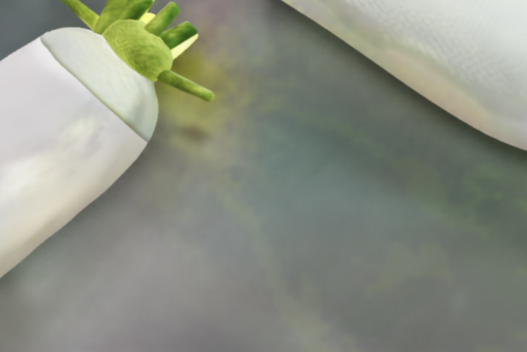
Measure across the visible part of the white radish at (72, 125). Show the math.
True span ≈ 5.8 cm
Edge pixels: (12, 53), (117, 178)
Apparent span = √((117 − 12)² + (178 − 53)²) = 163 px
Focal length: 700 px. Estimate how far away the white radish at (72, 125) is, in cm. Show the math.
Depth = focal length × true span ÷ apparent span = 700 × 5.8 ÷ 163 = 24.9 cm
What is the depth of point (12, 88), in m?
0.24
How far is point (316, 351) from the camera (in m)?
0.28
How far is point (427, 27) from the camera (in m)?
0.26
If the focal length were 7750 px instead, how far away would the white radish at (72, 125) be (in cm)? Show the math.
Depth = focal length × true span ÷ apparent span = 7750 × 5.8 ÷ 163 = 275.8 cm
